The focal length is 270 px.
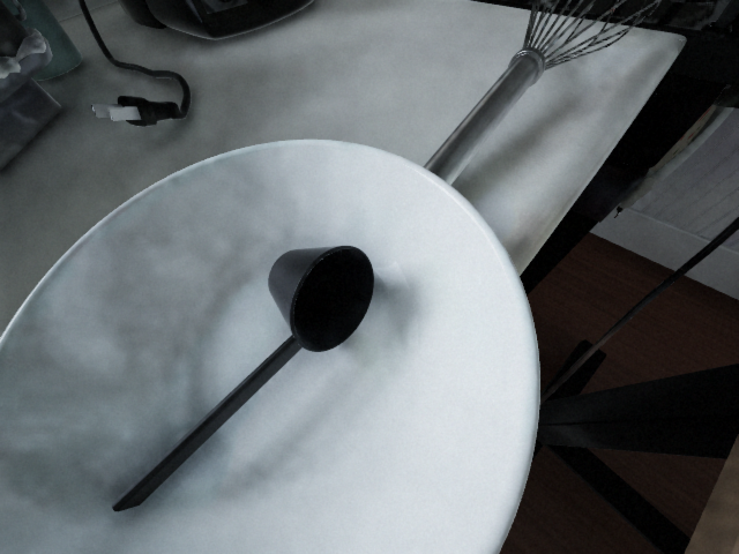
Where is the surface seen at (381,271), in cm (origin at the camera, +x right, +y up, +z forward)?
(0.5, 0.2, 10.6)

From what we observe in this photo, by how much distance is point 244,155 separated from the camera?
3.95 inches

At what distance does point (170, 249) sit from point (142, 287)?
1.6 centimetres

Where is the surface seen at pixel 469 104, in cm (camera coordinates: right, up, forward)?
(6.5, 11.2, 17.4)

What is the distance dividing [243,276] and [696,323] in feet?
4.92

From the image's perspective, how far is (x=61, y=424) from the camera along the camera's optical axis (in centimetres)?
6.9

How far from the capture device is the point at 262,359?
95 mm

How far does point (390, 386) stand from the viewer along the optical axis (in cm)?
8.7

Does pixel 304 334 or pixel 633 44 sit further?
pixel 633 44

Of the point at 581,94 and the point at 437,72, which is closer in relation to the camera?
the point at 581,94

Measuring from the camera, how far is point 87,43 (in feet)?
0.96

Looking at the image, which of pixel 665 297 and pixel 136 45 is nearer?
pixel 136 45

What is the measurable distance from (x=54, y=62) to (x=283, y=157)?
0.33 meters

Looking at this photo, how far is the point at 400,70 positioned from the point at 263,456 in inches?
9.88

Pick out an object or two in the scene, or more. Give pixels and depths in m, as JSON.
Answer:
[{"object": "small black utensil", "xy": [300, 292], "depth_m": 0.104}, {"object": "steel wire whisk", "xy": [500, 96], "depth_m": 0.130}]

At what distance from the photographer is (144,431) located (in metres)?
0.08

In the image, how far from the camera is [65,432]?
69mm

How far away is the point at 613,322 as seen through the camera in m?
0.98
